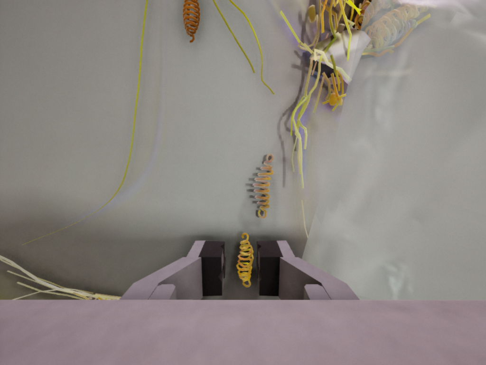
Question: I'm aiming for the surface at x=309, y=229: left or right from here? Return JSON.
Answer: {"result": "right"}

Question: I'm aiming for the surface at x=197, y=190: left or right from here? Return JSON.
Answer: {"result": "left"}

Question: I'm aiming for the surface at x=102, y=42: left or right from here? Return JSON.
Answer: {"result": "left"}

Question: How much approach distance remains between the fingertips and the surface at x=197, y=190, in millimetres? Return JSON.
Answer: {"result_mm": 7}

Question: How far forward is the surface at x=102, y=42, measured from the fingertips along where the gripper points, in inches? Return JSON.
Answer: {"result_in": 0.3}

